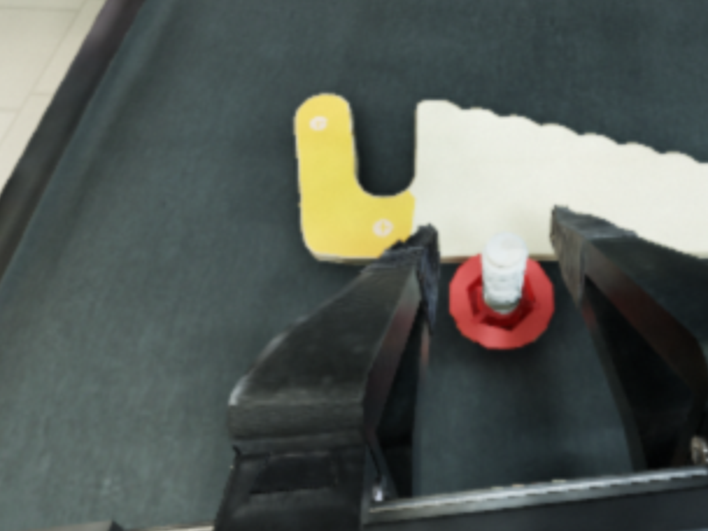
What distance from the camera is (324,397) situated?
0.246ft

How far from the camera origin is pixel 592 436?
0.142 m

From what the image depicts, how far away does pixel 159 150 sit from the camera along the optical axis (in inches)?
9.05

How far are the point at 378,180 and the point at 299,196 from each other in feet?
0.101

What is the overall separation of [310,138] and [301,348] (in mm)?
136

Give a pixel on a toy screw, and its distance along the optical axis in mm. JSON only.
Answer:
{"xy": [506, 292], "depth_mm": 136}

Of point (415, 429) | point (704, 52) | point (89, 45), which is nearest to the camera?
point (415, 429)

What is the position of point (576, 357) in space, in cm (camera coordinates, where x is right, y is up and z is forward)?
(7.4, -3.0, 15.2)

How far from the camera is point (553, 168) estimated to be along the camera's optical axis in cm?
17.5

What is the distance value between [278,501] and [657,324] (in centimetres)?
6.3

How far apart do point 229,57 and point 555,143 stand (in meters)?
0.152

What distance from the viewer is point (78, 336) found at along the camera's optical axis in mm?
201

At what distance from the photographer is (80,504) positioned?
17.6 cm

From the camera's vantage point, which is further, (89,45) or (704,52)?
(89,45)

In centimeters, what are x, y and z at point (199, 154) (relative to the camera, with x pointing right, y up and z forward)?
(-5.7, 4.5, 22.4)

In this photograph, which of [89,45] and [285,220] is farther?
[89,45]

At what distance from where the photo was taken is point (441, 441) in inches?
6.06

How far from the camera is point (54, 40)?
1533 millimetres
